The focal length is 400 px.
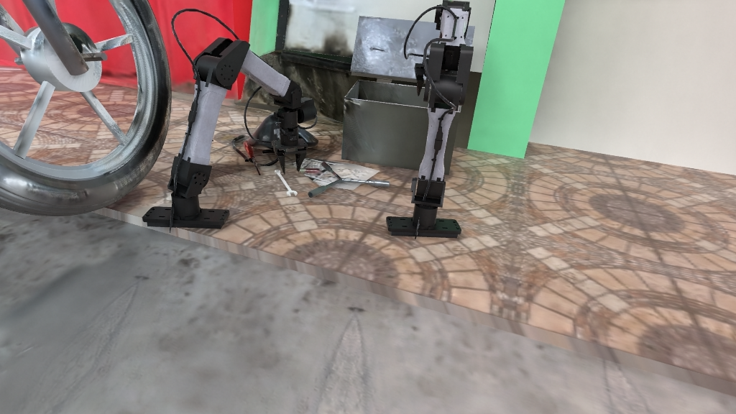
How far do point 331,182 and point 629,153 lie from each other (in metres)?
1.499

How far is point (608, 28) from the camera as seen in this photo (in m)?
1.766

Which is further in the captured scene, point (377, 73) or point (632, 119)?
point (632, 119)

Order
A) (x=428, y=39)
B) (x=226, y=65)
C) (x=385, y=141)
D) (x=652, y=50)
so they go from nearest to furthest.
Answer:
(x=226, y=65)
(x=385, y=141)
(x=428, y=39)
(x=652, y=50)

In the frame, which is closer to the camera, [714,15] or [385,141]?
[385,141]

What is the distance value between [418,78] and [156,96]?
793mm

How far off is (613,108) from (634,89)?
0.364ft

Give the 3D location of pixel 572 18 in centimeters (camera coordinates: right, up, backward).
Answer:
(91.3, 84.3, -179.5)

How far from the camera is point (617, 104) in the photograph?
1866 millimetres

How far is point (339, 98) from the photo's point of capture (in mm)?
2022

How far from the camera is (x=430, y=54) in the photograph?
0.855 metres

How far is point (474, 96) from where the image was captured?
1753 mm

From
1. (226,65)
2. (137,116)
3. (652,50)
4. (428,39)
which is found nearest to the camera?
(226,65)

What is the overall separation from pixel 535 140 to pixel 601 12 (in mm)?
611

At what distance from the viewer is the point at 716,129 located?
69.96 inches

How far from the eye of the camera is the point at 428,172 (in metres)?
1.015

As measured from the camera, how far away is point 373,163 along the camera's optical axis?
1.558m

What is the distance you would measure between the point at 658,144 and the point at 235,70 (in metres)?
1.901

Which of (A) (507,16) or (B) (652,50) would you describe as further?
(B) (652,50)

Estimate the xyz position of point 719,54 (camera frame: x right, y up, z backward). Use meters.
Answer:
(1.464, 0.637, -1.675)

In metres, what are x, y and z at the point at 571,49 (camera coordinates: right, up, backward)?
(0.931, 0.723, -1.842)

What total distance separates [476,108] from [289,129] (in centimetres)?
92.4

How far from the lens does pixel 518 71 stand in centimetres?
165.9
